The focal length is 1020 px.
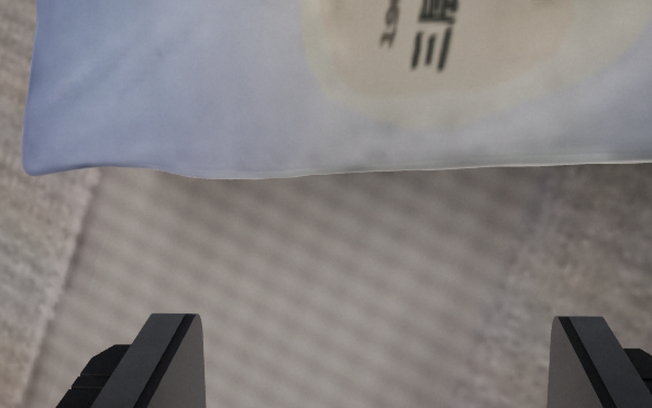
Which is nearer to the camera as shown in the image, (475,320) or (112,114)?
(112,114)

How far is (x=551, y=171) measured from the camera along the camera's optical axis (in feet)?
0.911

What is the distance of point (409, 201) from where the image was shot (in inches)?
11.52

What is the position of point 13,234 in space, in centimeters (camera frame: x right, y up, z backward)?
(-10.4, -1.0, -34.2)

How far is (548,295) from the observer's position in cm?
27.9

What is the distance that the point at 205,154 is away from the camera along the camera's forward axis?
21.0cm

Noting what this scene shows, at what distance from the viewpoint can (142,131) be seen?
0.216 metres

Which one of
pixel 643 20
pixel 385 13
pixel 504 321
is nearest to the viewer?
pixel 643 20

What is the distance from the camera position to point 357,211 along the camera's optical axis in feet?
0.979

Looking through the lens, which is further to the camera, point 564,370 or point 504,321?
point 504,321

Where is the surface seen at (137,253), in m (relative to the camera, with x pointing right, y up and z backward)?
(-0.060, -0.016, -0.325)

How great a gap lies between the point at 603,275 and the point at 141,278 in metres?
0.143

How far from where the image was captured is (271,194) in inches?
12.13

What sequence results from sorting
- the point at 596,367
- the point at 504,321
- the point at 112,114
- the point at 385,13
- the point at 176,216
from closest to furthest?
the point at 596,367
the point at 385,13
the point at 112,114
the point at 504,321
the point at 176,216

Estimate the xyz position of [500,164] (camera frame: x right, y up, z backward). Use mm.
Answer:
(32, 7, -185)

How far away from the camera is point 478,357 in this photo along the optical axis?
286mm

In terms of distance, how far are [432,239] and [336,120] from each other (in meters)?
0.103

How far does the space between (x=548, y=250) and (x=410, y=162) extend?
0.103 metres

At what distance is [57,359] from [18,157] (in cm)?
6.8

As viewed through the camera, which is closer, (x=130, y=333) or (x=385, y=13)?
(x=385, y=13)

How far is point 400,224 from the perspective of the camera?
294 millimetres

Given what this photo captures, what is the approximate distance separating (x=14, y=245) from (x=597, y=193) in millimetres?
191

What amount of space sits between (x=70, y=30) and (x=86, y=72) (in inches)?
0.40
